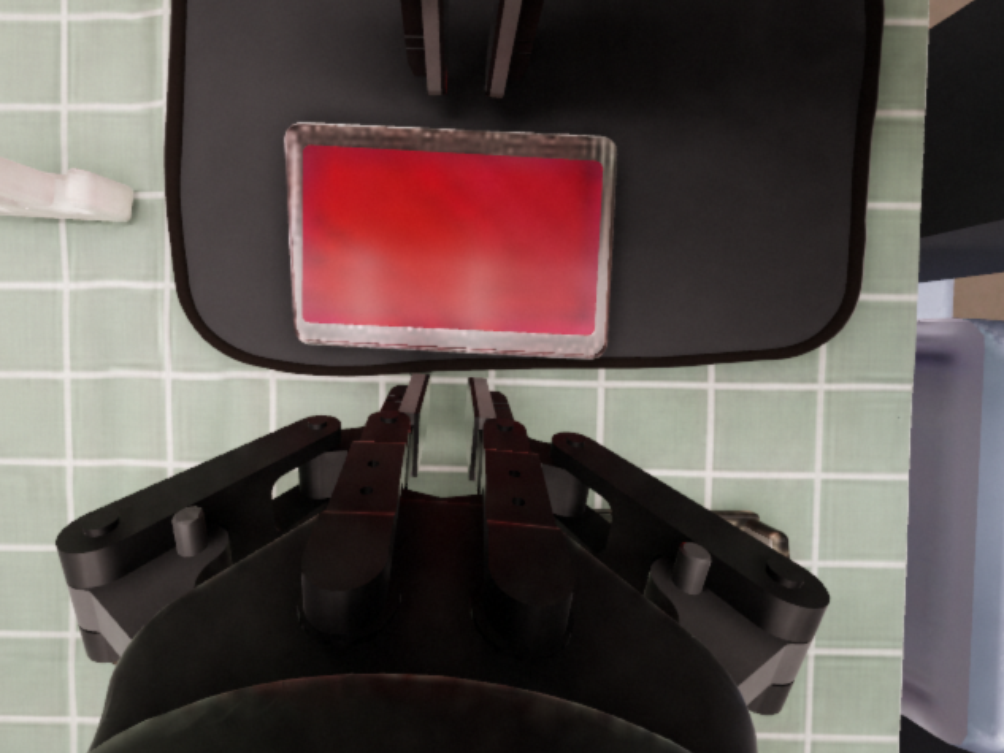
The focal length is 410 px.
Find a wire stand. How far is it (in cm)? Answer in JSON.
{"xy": [19, 194], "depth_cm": 15.3}
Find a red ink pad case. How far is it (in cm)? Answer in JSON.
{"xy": [544, 230], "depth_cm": 16.0}
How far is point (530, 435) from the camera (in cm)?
17.7
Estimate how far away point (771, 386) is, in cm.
17.6
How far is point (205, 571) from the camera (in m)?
0.073
